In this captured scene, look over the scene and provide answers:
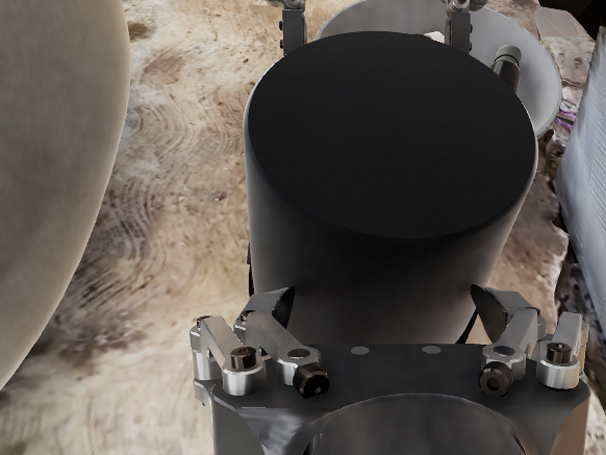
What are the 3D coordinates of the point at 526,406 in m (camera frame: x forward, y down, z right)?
(0.106, 0.041, 0.051)

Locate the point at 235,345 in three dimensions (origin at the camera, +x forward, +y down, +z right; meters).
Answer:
(0.134, 0.031, -0.017)

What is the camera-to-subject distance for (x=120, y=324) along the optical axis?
375 millimetres

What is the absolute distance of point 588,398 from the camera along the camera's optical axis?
0.357 ft

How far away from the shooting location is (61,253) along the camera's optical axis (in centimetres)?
30.1

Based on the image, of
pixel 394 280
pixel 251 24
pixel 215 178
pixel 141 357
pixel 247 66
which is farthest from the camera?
pixel 251 24

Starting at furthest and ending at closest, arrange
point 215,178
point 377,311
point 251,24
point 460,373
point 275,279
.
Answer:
point 251,24 > point 215,178 > point 275,279 > point 377,311 > point 460,373

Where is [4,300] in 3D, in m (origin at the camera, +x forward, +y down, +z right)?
(0.262, 0.034, -0.137)

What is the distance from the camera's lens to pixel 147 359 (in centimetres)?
35.9

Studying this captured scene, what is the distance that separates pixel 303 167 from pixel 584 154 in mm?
275

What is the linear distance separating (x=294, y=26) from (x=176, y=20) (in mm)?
345

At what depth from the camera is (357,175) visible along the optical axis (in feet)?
0.639

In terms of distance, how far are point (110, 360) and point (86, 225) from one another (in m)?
0.096

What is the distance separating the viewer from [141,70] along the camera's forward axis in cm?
52.9

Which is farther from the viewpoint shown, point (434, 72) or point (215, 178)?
point (215, 178)

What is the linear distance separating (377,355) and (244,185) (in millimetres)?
322

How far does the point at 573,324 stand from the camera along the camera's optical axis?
0.133 m

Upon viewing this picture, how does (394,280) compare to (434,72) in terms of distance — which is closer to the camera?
(394,280)

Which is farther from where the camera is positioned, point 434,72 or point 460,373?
point 434,72

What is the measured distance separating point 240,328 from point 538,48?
45.2cm

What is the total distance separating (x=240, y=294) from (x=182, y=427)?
9.7 centimetres

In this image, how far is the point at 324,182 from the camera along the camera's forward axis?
193 millimetres

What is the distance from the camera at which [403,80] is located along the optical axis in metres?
0.226
